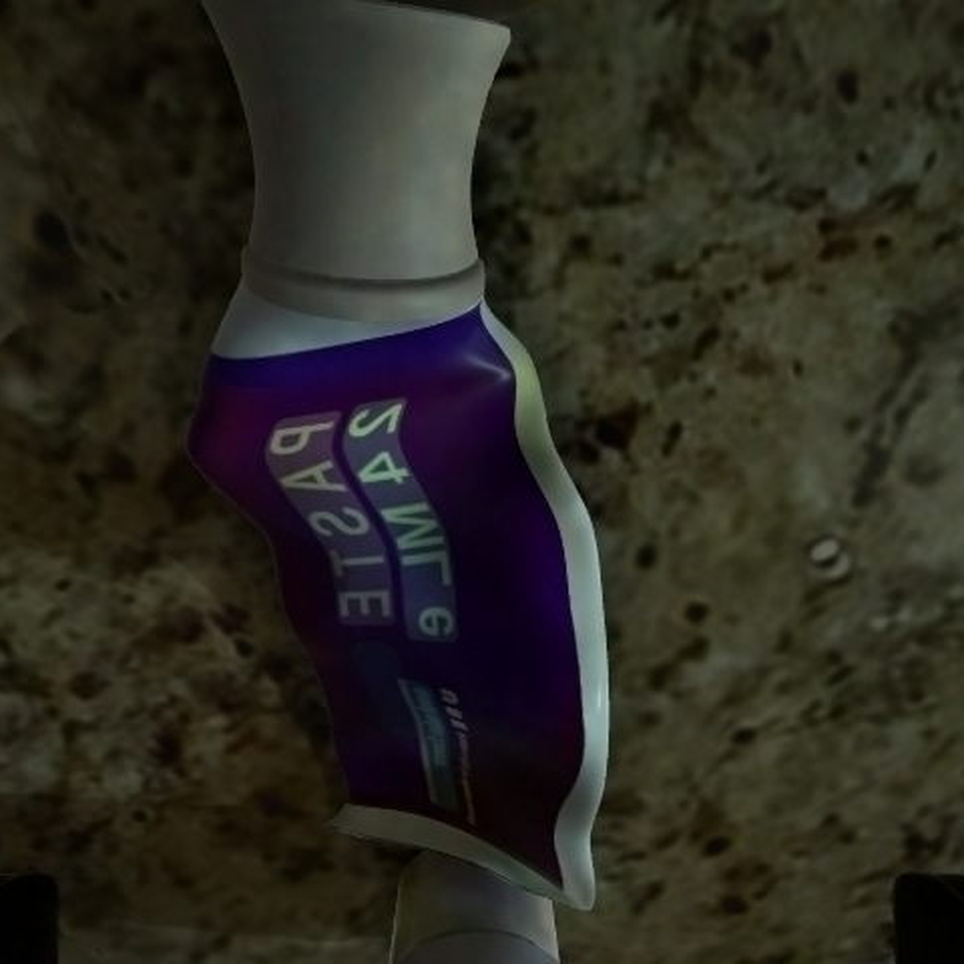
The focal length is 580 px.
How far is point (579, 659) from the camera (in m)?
0.087
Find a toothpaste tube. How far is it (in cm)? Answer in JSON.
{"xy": [452, 541], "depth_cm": 8.8}
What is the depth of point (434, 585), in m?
0.087
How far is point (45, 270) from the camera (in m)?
0.089
